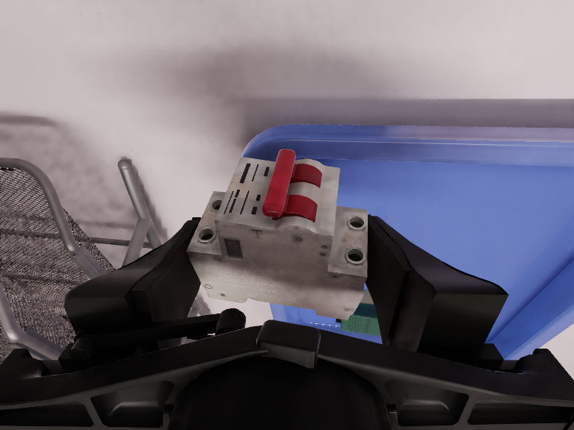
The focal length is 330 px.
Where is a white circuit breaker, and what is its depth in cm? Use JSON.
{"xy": [289, 222], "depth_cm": 11.3}
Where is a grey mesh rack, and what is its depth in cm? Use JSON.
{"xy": [9, 329], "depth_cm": 17.1}
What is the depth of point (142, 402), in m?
0.09
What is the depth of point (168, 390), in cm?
8.2
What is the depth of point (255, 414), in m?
0.06
